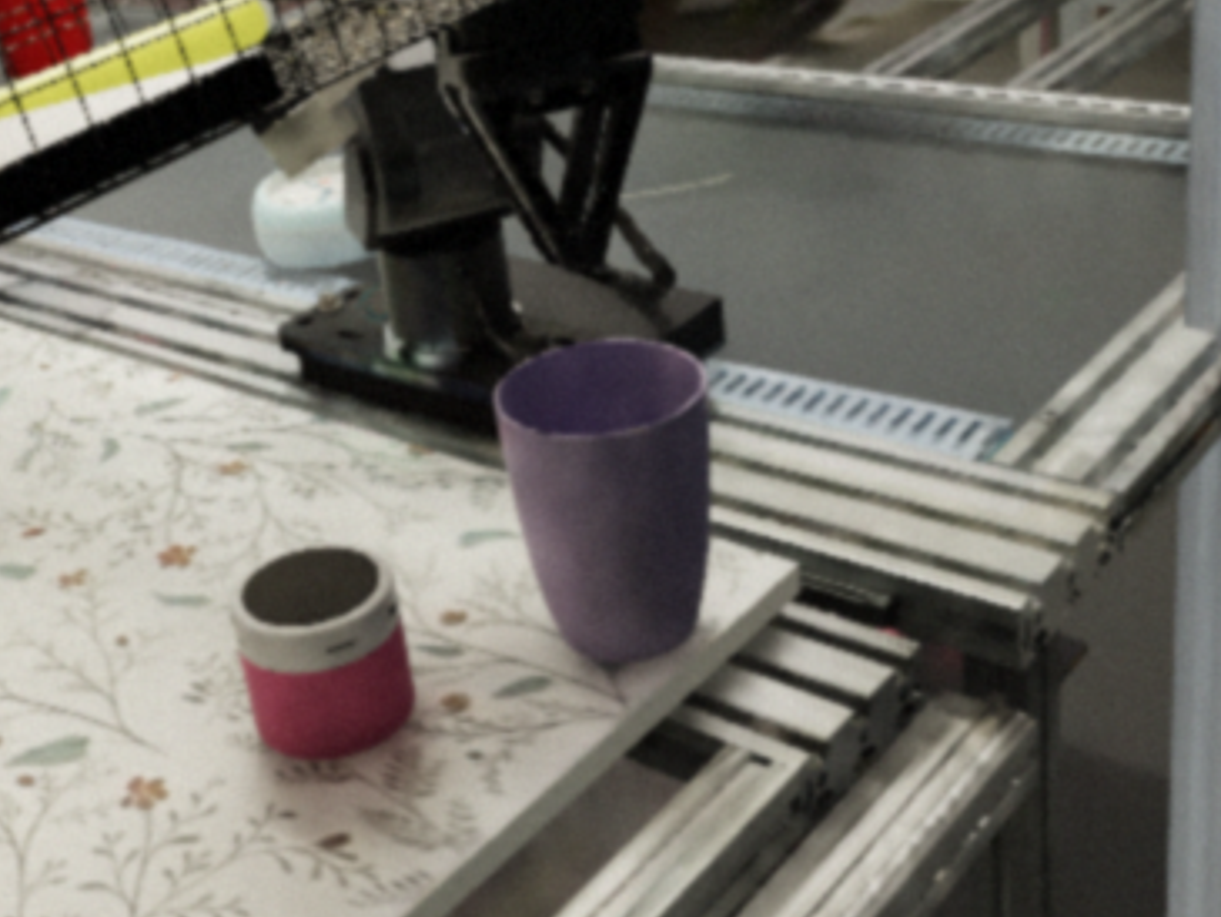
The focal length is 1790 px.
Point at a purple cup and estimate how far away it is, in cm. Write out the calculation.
Pixel: (640, 533)
Endpoints: (598, 341), (608, 662)
Size in pixels = √((608 - 598)² + (662 - 341)²) = 321 px
True size ≈ 12.1 cm
Distance = focal length · true size / size in pixels = 1790 · 12.1 / 321 = 67.5 cm
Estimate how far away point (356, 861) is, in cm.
59.6
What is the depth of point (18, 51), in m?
1.58
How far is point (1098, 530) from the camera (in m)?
0.73
